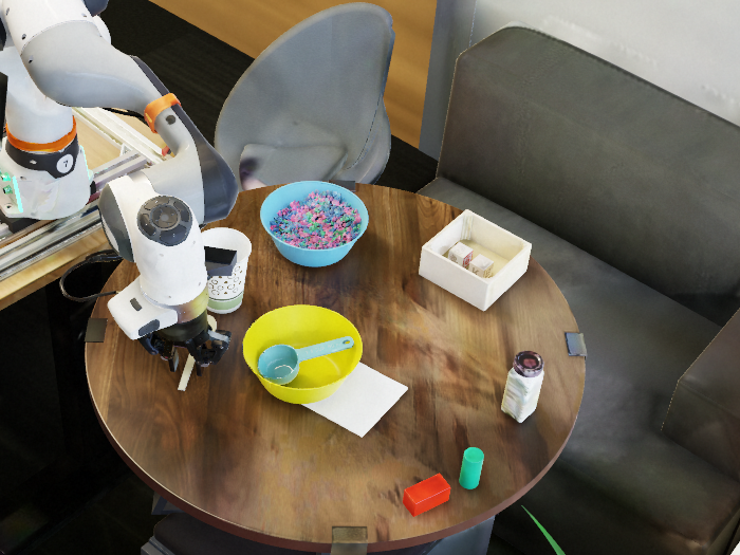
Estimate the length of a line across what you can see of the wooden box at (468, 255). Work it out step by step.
True span ≈ 15.4 cm
Edge pixels: (434, 236), (515, 282)
Span in pixels = √((515 - 434)² + (282 - 236)²) = 93 px
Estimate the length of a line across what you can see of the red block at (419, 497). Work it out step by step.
True span ≈ 6.7 cm
Edge pixels: (404, 505), (448, 484)
Span in pixels = √((448 - 404)² + (505 - 484)²) = 49 px
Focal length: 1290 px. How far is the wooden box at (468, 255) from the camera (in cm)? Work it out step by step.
Depth = focal length × true span / span in pixels = 1290 × 15.4 / 93 = 213.6 cm
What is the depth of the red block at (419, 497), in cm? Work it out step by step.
Depth = focal length × true span / span in pixels = 1290 × 6.7 / 49 = 176.4 cm
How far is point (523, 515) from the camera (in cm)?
288.7
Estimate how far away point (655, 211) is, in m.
3.029
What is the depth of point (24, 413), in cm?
313.1
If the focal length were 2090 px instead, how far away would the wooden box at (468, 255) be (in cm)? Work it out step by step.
Depth = focal length × true span / span in pixels = 2090 × 15.4 / 93 = 346.1 cm
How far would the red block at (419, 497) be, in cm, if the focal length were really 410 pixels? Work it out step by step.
Depth = focal length × true span / span in pixels = 410 × 6.7 / 49 = 56.1 cm
